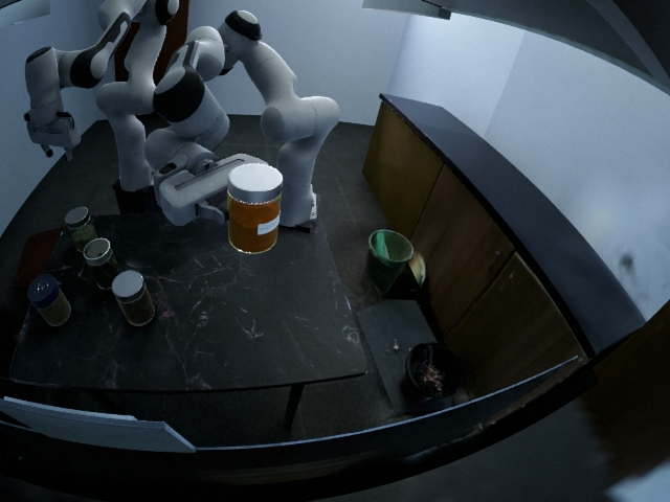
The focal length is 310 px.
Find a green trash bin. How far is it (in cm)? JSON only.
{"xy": [380, 257], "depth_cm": 158.6}
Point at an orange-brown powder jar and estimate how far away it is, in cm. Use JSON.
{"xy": [251, 218], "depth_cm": 41.8}
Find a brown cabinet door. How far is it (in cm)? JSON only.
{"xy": [456, 225], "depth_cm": 155.8}
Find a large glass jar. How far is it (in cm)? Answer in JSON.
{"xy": [144, 305], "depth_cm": 60.7}
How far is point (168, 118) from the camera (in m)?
0.451
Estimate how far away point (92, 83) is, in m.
0.501
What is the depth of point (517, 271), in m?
1.149
